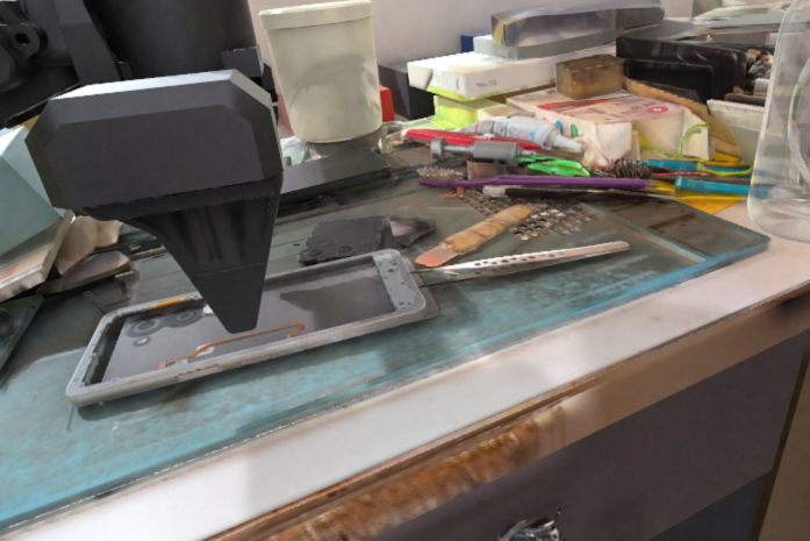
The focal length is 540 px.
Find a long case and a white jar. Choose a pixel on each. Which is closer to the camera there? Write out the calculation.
Long case: pixel (642, 7), depth ≈ 55.0 cm
White jar: pixel (344, 61), depth ≈ 45.7 cm
Depths: 45.7 < 55.0
Answer: white jar
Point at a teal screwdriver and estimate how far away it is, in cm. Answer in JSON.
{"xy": [696, 186], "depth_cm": 36.9}
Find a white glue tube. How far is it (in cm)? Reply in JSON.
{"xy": [525, 123], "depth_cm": 44.1}
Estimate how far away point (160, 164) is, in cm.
14.5
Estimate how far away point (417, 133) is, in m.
0.50
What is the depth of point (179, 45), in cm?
19.1
